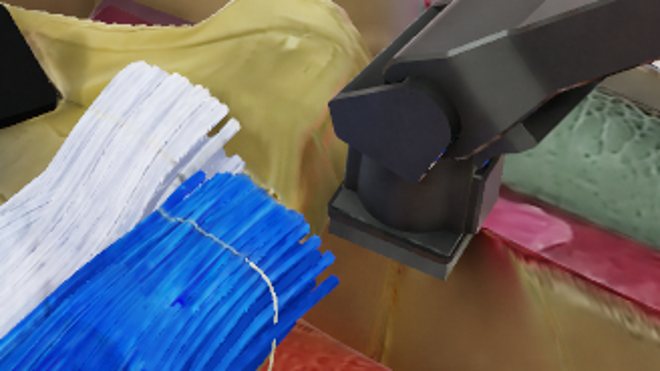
(1) Could you estimate how far the blue pipe cleaners at column 137, row 319 is from the camera?
Solution: Roughly 2.21 meters.
(2) how much further back is the surface at column 512, row 347 compared to the surface at column 170, row 190
Solution: Roughly 0.43 meters farther from the camera.
(3) Tell me the distance from the viewpoint to the surface at column 85, row 285.
Solution: Somewhere near 2.22 meters.
(4) How far does the surface at column 512, row 347 sit from the blue pipe cleaners at column 137, row 319?
Solution: It's about 0.54 meters.
(5) Give the depth of the surface at column 475, row 134 relative to the camera.
Solution: Roughly 2.19 meters from the viewpoint.
